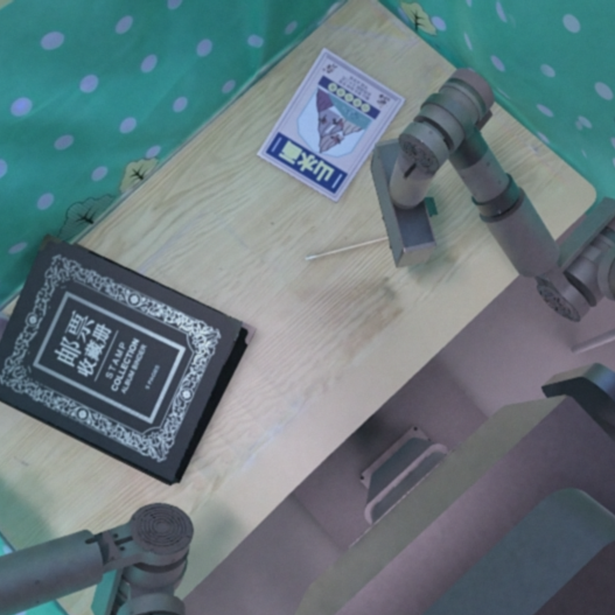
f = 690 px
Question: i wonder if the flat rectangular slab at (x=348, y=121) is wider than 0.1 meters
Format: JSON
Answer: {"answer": true}

